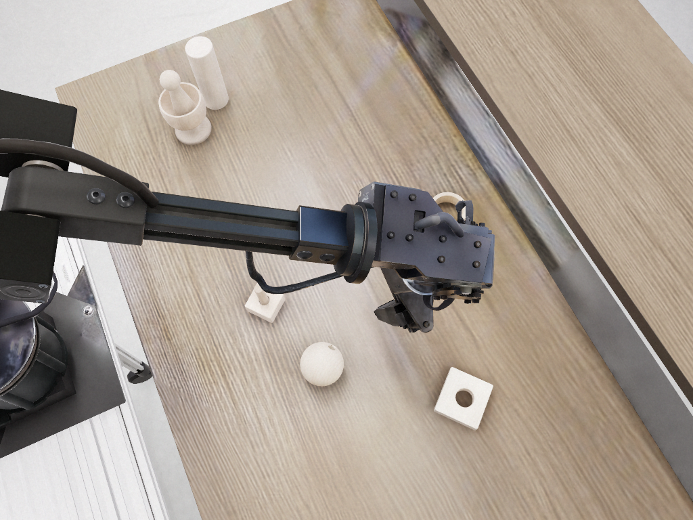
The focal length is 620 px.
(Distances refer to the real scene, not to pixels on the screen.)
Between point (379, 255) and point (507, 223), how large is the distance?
1.112 ft

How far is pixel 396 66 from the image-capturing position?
2.425 feet

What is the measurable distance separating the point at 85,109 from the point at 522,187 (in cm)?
51.1

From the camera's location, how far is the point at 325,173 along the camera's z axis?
2.253 ft

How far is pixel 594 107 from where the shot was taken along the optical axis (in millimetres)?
549

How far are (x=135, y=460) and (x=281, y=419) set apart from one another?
5.60 inches

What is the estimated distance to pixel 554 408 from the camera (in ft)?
1.91

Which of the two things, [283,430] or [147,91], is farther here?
[147,91]

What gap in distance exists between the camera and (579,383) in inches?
23.26

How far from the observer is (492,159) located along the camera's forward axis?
2.264 feet

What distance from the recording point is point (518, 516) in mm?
549

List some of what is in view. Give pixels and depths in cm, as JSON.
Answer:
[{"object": "wooden cup", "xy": [191, 128], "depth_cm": 67.6}, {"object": "square tile", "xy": [477, 407], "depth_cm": 57.6}, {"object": "pale wooden cylinder", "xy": [211, 92], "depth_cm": 69.4}, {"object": "wooden ball", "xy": [329, 367], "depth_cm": 56.6}]

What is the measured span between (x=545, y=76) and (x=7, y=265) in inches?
18.43

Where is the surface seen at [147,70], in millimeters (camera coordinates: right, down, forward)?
(-240, -229, 749)

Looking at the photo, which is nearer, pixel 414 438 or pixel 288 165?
pixel 414 438

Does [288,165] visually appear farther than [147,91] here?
No

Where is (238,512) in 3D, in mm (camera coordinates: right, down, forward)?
(-97, 226, 558)

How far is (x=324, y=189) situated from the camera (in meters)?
0.68
